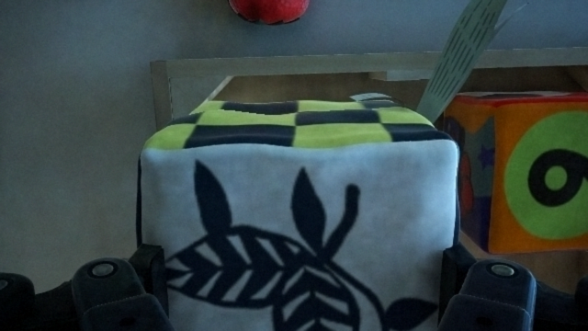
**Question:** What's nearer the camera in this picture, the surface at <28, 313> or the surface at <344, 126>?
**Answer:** The surface at <28, 313>

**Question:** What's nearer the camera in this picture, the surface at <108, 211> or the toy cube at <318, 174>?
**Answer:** The toy cube at <318, 174>

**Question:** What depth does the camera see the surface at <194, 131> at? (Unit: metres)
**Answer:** 0.117 meters

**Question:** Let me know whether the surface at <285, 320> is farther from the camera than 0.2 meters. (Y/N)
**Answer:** N

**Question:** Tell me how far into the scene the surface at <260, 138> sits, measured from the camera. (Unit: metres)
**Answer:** 0.109 meters

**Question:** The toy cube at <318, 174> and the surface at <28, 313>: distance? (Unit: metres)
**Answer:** 0.064 meters

